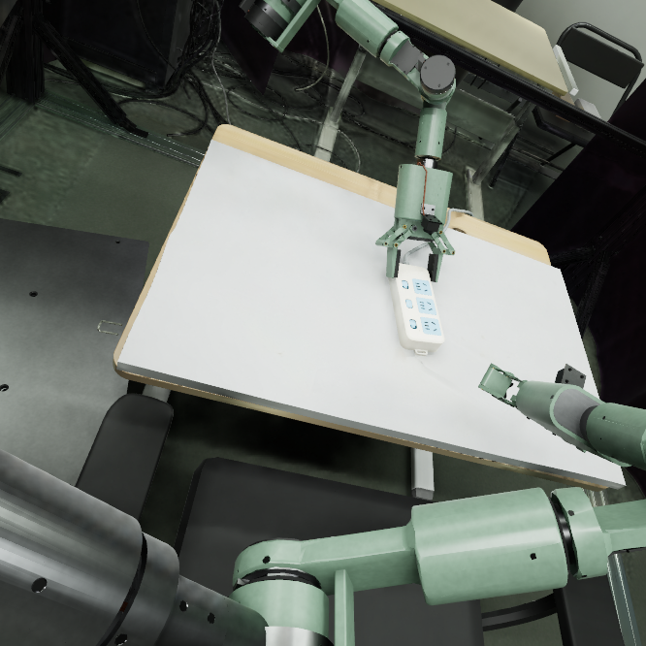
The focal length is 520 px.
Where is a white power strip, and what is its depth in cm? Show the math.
Location: (421, 316)
Endpoints: (395, 313), (436, 303)
Size in the image = sqrt((436 - 395)^2 + (313 - 303)^2) = 42 px
Physical size ≈ 7.6 cm
Depth = focal length * physical size / size in the image = 520 * 7.6 / 42 = 94.1 cm
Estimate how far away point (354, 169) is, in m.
2.26
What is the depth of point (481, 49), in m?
1.71
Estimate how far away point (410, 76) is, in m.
0.88
